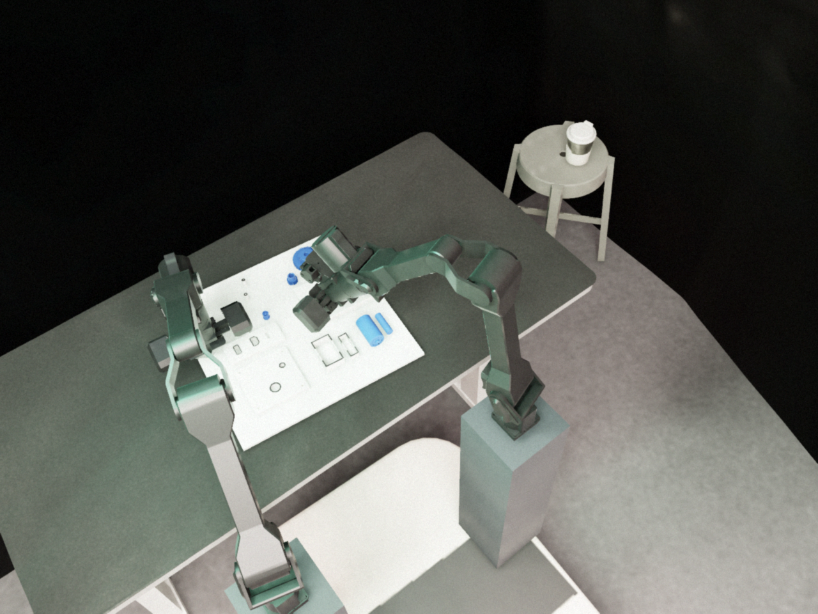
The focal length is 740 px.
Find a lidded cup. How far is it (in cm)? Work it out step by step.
Pixel: (581, 149)
Endpoints: (580, 165), (581, 122)
Size in pixels = sqrt((581 - 580)^2 + (165 - 122)^2) = 43 px
Physical size: about 13.1 cm
Distance = focal length * physical size / size in pixels = 740 * 13.1 / 43 = 225.4 cm
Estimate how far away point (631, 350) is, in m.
2.437
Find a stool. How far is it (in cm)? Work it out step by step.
Pixel: (555, 180)
Endpoints: (505, 182), (611, 193)
Size in pixels = sqrt((611 - 505)^2 + (193 - 182)^2) = 107 px
Physical size: about 34.3 cm
Distance = focal length * physical size / size in pixels = 740 * 34.3 / 107 = 237.2 cm
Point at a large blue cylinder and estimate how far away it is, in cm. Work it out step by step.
Pixel: (370, 334)
Endpoints: (360, 316), (379, 344)
Size in pixels = sqrt((379 - 360)^2 + (344 - 316)^2) = 34 px
Physical size: about 6.7 cm
Distance = focal length * physical size / size in pixels = 740 * 6.7 / 34 = 145.8 cm
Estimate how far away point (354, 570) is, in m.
1.771
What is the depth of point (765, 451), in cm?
221.1
